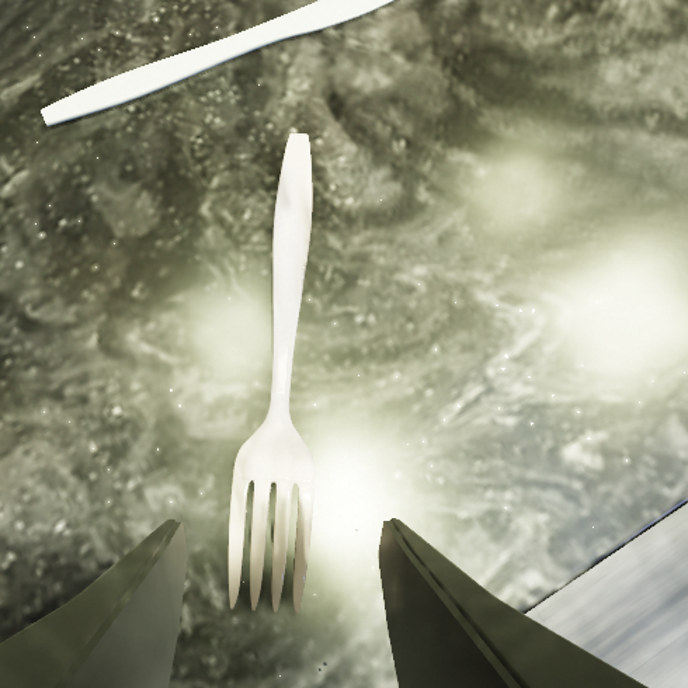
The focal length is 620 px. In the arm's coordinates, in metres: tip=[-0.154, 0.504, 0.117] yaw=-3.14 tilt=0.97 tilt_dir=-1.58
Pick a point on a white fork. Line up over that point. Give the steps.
White fork: pixel (287, 452)
Spot straight below the gripper: (278, 523)
Gap right in the picture ≈ 0.003 m
Gap up in the picture ≈ 0.021 m
Picture right, in the arm's axes = (cos(yaw), sin(yaw)) = (cos(-3.14), sin(-3.14)) = (-1.000, -0.002)
Picture up, in the arm's axes = (-sin(yaw), cos(yaw)) = (0.002, -1.000)
Move = gap right × picture right + gap up × picture up = 0.003 × (-1.000, -0.002) + 0.021 × (0.002, -1.000) = (-0.003, -0.021) m
Target = tip + move = (-0.154, 0.504) + (-0.003, -0.021) = (-0.157, 0.483) m
Length of the move = √((-0.003)² + (-0.021)²) = 0.021 m
Lined up before moving (within 0.02 m)? 0.021 ≥ 0.02, so no
